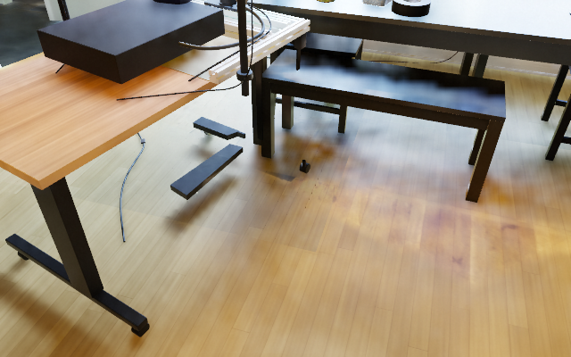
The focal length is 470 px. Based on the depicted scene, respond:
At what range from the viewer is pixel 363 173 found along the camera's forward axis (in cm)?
228.2

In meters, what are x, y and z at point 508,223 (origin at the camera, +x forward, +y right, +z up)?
(2.006, 0.957, -0.193)

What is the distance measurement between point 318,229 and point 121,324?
32.86 inches

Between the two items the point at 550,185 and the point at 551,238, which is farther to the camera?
the point at 550,185

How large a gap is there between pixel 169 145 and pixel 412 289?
4.703 ft

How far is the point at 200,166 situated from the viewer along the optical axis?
7.040ft

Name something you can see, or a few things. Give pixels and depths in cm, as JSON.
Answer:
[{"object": "bench", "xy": [455, 102], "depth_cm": 194.6}, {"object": "cable", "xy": [120, 212], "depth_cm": 202.1}]

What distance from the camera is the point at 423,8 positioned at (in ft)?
6.152

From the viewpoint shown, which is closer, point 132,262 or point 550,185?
point 132,262

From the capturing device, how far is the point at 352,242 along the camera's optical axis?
1906 mm

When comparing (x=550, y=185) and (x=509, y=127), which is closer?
(x=550, y=185)

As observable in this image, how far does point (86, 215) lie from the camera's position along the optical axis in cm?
201.8

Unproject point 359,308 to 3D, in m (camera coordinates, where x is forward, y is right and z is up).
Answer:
(1.646, 0.262, -0.456)

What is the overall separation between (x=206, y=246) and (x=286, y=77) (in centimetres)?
83.6

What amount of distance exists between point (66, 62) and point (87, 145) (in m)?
0.426

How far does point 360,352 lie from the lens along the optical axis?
150.9cm

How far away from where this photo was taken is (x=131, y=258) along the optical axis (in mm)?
1823

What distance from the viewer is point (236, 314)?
161.9 cm
